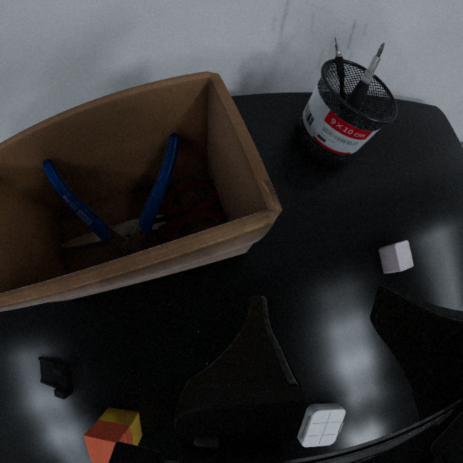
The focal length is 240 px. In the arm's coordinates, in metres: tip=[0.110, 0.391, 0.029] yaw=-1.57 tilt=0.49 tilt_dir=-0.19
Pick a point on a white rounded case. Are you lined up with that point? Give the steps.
White rounded case: at (326, 422)
Going straight down, the gripper lands at: (266, 298)
Offset right in the picture ~ 0.062 m
Offset up in the picture ~ -0.145 m
Picture right, in the arm's axes = (cos(yaw), sin(yaw)) = (cos(-1.57), sin(-1.57)) = (0.001, -1.000)
Picture up, in the arm's axes = (-sin(yaw), cos(yaw)) = (1.000, 0.001)
Move = offset right * picture right + offset up * picture up = 0.062 * (0.001, -1.000) + (-0.145) * (1.000, 0.001) = (-0.145, -0.062) m
Target = tip + move = (0.110, 0.391) + (-0.145, -0.062) = (-0.035, 0.329) m
Distance to move = sqrt((-0.145)**2 + (-0.062)**2) = 0.158 m
Lined up (within 0.02 m)? 0.158 >= 0.02, so no
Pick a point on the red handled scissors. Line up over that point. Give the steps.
Red handled scissors: at (202, 213)
Going straight down, the gripper lands at: (266, 298)
Offset right in the picture ~ -0.063 m
Offset up in the picture ~ 0.082 m
Picture right, in the arm's axes = (cos(yaw), sin(yaw)) = (cos(-1.57), sin(-1.57)) = (0.001, -1.000)
Picture up, in the arm's axes = (-sin(yaw), cos(yaw)) = (1.000, 0.001)
Move = offset right * picture right + offset up * picture up = -0.063 * (0.001, -1.000) + 0.082 * (1.000, 0.001) = (0.082, 0.063) m
Target = tip + move = (0.110, 0.391) + (0.082, 0.063) = (0.192, 0.454) m
Distance to move = sqrt(0.082**2 + 0.063**2) = 0.103 m
Lined up to begin with (within 0.02 m)? 0.103 >= 0.02, so no
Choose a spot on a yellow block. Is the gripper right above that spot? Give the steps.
Yellow block: at (112, 414)
Going straight down, the gripper lands at: (266, 298)
Offset right in the picture ~ -0.159 m
Offset up in the picture ~ -0.126 m
Picture right, in the arm's axes = (cos(yaw), sin(yaw)) = (cos(-1.57), sin(-1.57)) = (0.001, -1.000)
Picture up, in the arm's axes = (-sin(yaw), cos(yaw)) = (1.000, 0.001)
Move = offset right * picture right + offset up * picture up = -0.159 * (0.001, -1.000) + (-0.126) * (1.000, 0.001) = (-0.126, 0.159) m
Target = tip + move = (0.110, 0.391) + (-0.126, 0.159) = (-0.016, 0.550) m
Distance to move = sqrt((-0.126)**2 + 0.159**2) = 0.203 m
Lined up (within 0.02 m)? 0.203 >= 0.02, so no
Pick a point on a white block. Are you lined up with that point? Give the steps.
White block: at (396, 255)
Going straight down, the gripper lands at: (266, 298)
Offset right in the picture ~ 0.146 m
Offset up in the picture ~ 0.033 m
Picture right, in the arm's axes = (cos(yaw), sin(yaw)) = (cos(-1.57), sin(-1.57)) = (0.001, -1.000)
Picture up, in the arm's axes = (-sin(yaw), cos(yaw)) = (1.000, 0.001)
Move = offset right * picture right + offset up * picture up = 0.146 * (0.001, -1.000) + 0.033 * (1.000, 0.001) = (0.033, -0.146) m
Target = tip + move = (0.110, 0.391) + (0.033, -0.146) = (0.143, 0.245) m
Distance to move = sqrt(0.033**2 + (-0.146)**2) = 0.150 m
Lined up (within 0.02 m)? 0.150 >= 0.02, so no
